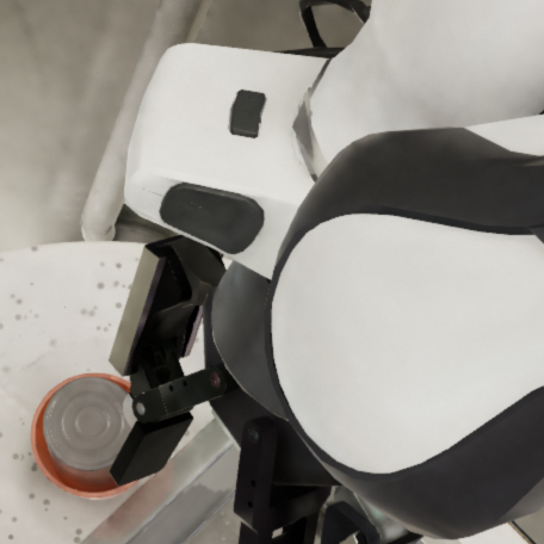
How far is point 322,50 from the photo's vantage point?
2.444 feet

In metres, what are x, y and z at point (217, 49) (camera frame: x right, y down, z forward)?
(-0.017, -0.070, 0.665)

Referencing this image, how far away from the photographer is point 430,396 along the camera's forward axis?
0.48 metres

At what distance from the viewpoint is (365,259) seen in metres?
0.48

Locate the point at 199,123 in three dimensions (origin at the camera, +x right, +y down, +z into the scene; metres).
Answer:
(-0.022, -0.045, 0.638)

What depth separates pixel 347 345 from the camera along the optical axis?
0.49 metres

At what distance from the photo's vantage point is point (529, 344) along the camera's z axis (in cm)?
46.0

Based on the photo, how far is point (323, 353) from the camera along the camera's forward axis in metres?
0.49

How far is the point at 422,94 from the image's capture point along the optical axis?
0.58 m

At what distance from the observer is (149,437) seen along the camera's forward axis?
777 millimetres

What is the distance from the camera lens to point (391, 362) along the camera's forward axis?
0.48 meters
